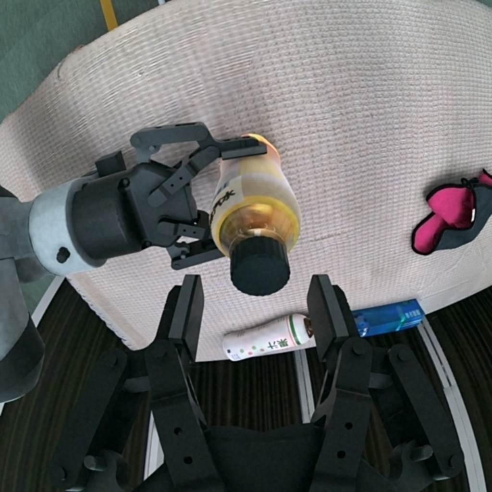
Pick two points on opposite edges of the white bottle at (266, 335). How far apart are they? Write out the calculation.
Actual size ~ 5.7 cm
Opposite edges: (264, 324), (271, 351)
Size in pixels = sqrt((271 - 264)**2 + (351 - 324)**2) = 28 px
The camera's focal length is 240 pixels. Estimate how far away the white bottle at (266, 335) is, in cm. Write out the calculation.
Distance = focal length * actual size / size in pixels = 240 * 5.7 / 28 = 48.9 cm
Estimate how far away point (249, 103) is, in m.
0.245
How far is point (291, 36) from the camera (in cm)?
19.3
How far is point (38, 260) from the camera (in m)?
0.156
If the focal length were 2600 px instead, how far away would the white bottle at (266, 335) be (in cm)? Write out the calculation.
Distance = focal length * actual size / size in pixels = 2600 * 5.7 / 28 = 529.3 cm
